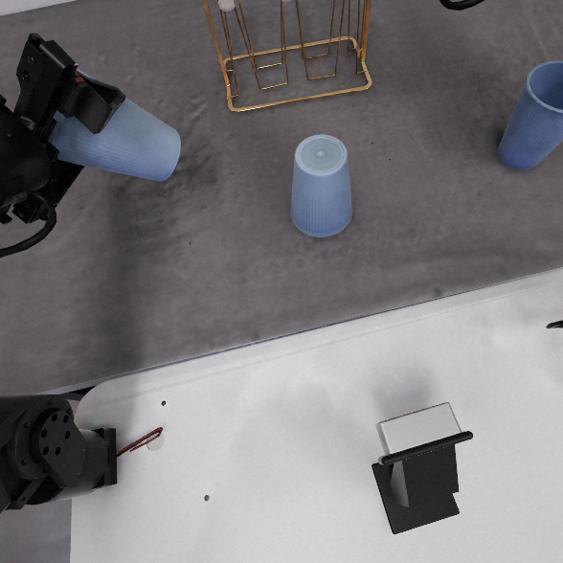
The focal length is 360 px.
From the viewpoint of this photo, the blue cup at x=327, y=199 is 416 millimeters away.
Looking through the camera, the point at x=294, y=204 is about 455 millimeters away.
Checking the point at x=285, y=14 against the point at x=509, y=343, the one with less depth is the point at x=509, y=343.
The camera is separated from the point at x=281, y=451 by 374 millimeters.
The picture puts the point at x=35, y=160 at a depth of 268 millimeters.
